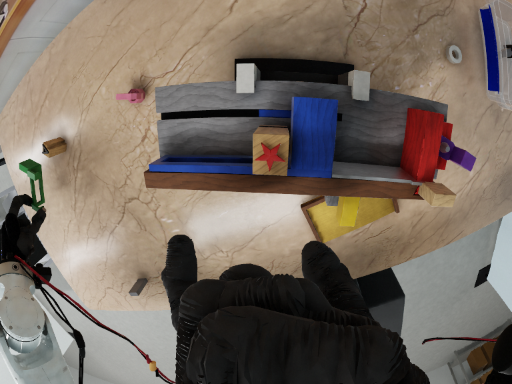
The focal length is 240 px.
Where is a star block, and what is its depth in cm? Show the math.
Pixel: (266, 142)
Edge pixels: (252, 149), (288, 150)
Apparent size = sqrt((288 - 252)**2 + (150 - 149)**2) = 36 px
True size ~ 2.2 cm
Depth = focal length * true size / apparent size = 240 * 2.2 / 36 = 14.7 cm
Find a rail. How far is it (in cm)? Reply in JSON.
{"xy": [339, 187], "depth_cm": 16.6}
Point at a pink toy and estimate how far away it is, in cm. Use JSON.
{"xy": [131, 95], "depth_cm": 28.3}
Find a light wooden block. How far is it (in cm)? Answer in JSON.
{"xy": [444, 198], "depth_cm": 13.5}
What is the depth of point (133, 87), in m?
0.320
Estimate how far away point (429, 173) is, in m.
0.153
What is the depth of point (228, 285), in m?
0.060
